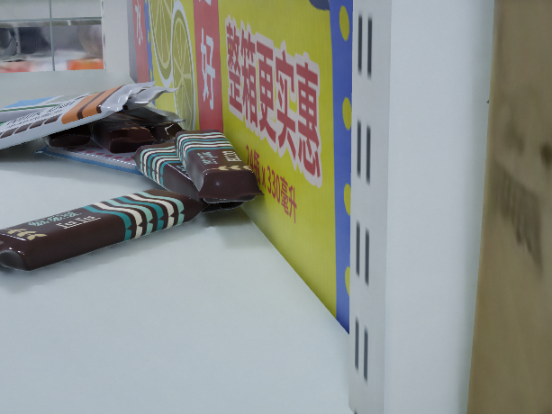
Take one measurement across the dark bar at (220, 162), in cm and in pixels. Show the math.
True span ≈ 3.0 cm
Edges: (190, 179), (238, 154)
Apparent span = √((238 − 190)² + (179 − 154)²) = 54 px
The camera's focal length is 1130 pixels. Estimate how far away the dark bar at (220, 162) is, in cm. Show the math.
Depth = focal length × true span ÷ apparent span = 1130 × 3.0 ÷ 54 = 62.8 cm
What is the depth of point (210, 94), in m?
0.72
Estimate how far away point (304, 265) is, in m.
0.52
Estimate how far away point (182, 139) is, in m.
0.66
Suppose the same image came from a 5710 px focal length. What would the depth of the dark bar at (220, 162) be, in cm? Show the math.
Depth = focal length × true span ÷ apparent span = 5710 × 3.0 ÷ 54 = 317.2 cm
